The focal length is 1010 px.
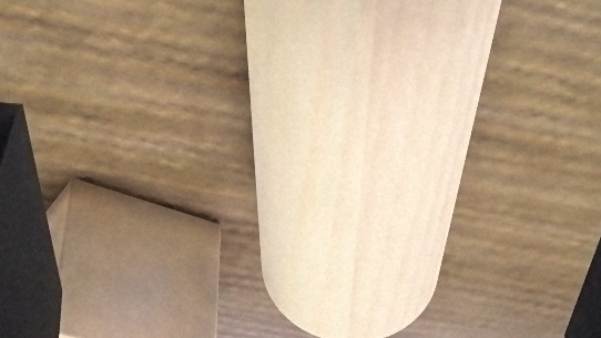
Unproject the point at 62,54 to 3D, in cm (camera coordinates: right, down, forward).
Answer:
(-3.5, -1.7, 14.8)

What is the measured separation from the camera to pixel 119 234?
17.1 centimetres

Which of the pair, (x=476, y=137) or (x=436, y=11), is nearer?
(x=436, y=11)

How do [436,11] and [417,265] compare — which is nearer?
[436,11]

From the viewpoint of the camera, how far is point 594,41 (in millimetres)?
147

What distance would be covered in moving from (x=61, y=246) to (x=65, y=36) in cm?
3.8

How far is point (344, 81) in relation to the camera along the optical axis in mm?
108

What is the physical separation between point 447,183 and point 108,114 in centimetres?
5.8

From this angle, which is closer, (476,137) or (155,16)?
(155,16)

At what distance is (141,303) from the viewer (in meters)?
0.167

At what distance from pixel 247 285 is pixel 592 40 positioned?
9.0cm

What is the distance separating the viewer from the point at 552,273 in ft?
0.666

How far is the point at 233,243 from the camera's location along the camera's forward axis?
0.192m

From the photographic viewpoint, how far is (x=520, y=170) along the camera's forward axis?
173 mm

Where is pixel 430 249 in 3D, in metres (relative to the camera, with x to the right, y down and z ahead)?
(0.019, 0.012, 0.144)

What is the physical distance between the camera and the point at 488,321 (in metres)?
0.221
